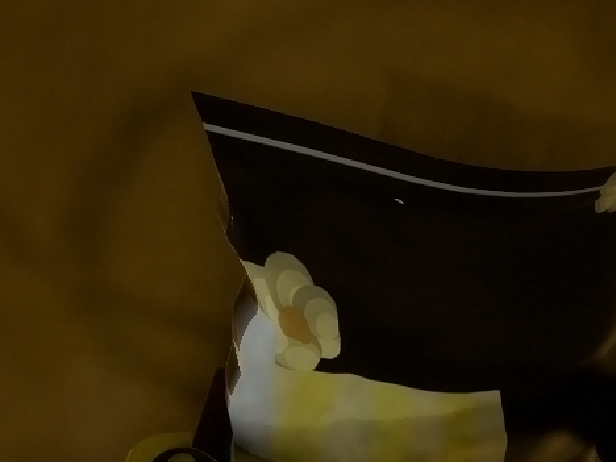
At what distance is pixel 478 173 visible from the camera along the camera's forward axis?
0.111 meters

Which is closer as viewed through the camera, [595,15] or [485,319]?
[485,319]

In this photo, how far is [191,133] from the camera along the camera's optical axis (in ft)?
0.445

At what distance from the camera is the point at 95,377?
0.145 m

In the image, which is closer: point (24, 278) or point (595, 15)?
point (24, 278)

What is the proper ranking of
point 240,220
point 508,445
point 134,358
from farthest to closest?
point 134,358 > point 508,445 > point 240,220

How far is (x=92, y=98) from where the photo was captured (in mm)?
126

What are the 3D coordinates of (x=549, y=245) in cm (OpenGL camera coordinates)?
(4.5, -0.3, -12.4)

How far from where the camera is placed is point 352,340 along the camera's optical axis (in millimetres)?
109

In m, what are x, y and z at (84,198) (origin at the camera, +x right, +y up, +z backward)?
(-0.044, 0.006, -0.132)

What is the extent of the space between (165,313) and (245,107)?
6.6 centimetres

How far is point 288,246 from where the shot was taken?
0.338 feet

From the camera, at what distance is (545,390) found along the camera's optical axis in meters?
0.124

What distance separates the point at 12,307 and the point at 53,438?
0.033 m

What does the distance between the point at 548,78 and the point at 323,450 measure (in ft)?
0.352

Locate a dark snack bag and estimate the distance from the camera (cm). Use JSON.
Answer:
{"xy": [346, 378], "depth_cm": 11.2}

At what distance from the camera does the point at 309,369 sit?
4.32 inches
